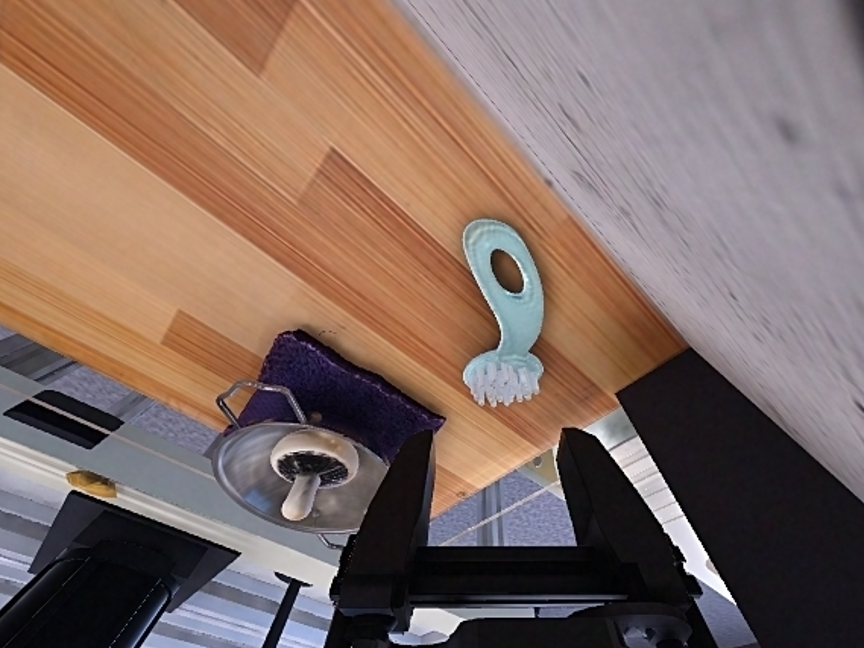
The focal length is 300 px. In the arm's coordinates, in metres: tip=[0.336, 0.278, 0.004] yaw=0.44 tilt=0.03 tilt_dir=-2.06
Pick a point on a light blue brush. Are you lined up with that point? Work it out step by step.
Light blue brush: pixel (497, 366)
Going straight down, the gripper lands at: (493, 382)
Gap right in the picture ~ 0.001 m
Gap up in the picture ~ 0.015 m
Picture right, in the arm's axes = (cos(yaw), sin(yaw)) = (cos(0.44), sin(0.44)) = (0.905, 0.426)
Picture up, in the arm's axes = (-sin(yaw), cos(yaw)) = (-0.426, 0.905)
Move = gap right * picture right + gap up * picture up = 0.001 * (0.905, 0.426) + 0.015 * (-0.426, 0.905) = (-0.005, 0.014) m
Goal = tip + move = (0.336, 0.278) + (-0.005, 0.014) = (0.331, 0.292) m
Distance to move = sqrt((-0.005)**2 + 0.014**2) = 0.015 m
Lined up (within 0.02 m)? 0.015 < 0.02, so yes
